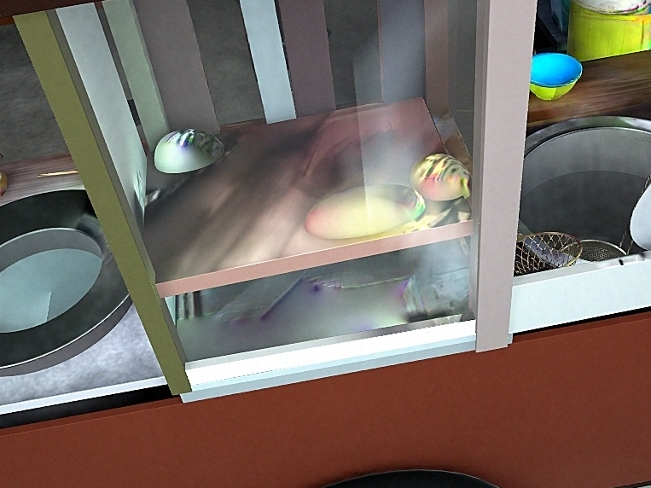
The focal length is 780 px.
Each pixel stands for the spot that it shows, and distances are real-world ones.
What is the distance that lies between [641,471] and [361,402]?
26.28 inches

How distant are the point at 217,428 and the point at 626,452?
0.79 m

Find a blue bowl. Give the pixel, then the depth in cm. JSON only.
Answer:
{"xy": [549, 62], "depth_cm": 161.9}

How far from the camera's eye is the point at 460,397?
1.28m

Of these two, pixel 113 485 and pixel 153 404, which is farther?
pixel 113 485

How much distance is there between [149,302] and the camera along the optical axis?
102.5 cm

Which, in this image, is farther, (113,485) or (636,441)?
(636,441)

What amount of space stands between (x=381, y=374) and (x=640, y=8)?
98.7cm

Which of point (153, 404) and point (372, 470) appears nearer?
point (153, 404)

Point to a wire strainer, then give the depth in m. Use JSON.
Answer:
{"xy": [523, 238], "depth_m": 1.249}

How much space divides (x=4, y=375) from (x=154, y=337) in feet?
0.99

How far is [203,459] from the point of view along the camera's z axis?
1.29 metres

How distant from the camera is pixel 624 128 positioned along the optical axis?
144.2 cm

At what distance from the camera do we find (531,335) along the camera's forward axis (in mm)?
1203

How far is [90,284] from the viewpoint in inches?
53.25

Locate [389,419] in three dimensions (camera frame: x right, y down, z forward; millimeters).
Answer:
(106, 291, 1289)

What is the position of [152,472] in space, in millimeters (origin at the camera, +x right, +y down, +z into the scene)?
(-290, 382, 1298)

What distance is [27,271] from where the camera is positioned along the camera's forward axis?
1.39 meters

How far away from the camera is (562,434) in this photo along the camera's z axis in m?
1.40
